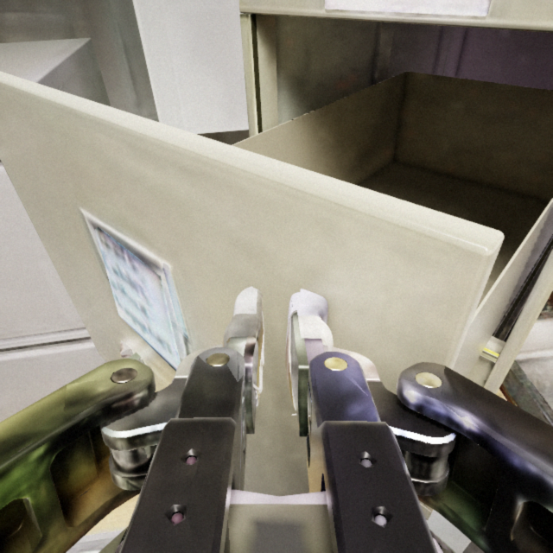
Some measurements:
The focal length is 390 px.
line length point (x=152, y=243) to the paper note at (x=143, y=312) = 65 millimetres
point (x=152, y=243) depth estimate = 189 millimetres
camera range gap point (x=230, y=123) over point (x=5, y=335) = 353 millimetres
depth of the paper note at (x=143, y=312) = 238 millimetres
